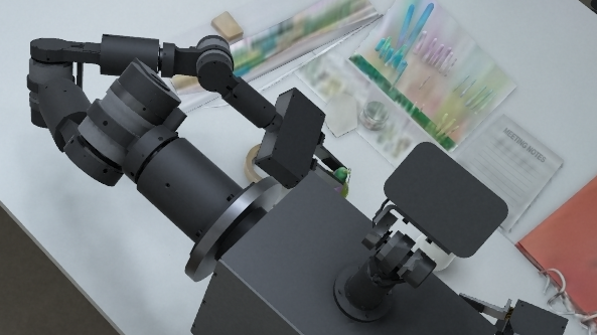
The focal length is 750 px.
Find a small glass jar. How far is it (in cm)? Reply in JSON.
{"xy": [374, 121], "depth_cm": 156.2}
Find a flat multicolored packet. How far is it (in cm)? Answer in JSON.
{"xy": [446, 68], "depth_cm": 171.6}
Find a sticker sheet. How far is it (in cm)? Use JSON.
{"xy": [324, 81], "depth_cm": 163.1}
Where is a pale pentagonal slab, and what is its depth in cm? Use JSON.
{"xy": [339, 115], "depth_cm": 158.8}
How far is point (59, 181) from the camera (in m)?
1.384
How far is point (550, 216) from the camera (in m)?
1.562
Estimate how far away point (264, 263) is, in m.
0.844
